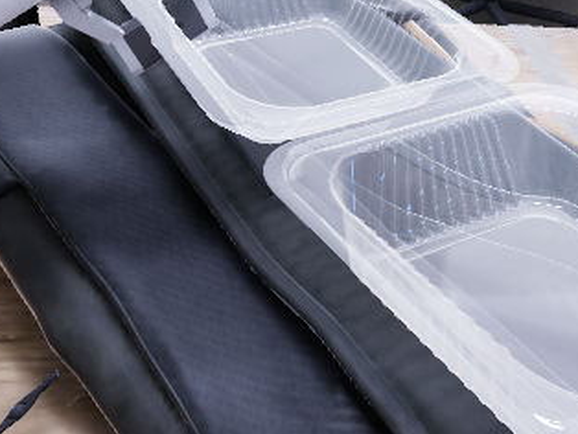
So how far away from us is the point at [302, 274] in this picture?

296mm

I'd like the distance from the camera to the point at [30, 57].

416mm

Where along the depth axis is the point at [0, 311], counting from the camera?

341mm

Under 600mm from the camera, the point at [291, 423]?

Yes

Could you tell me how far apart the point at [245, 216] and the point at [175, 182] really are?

52mm

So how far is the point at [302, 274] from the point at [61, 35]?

271mm

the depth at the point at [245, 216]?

319mm

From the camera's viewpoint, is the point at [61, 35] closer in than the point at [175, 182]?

No

